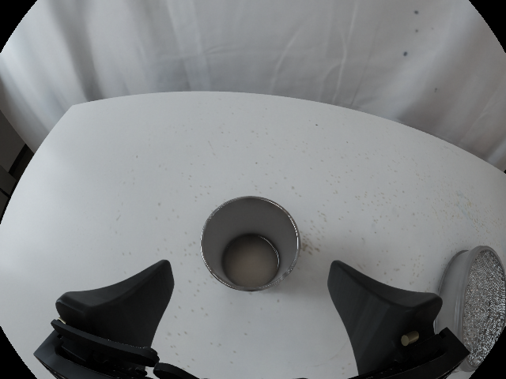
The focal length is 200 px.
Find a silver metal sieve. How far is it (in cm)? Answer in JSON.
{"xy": [461, 266], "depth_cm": 14.6}
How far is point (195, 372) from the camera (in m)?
0.134
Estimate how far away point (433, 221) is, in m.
0.217
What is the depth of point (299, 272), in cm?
19.3
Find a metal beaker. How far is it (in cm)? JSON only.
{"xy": [248, 231], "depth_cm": 20.9}
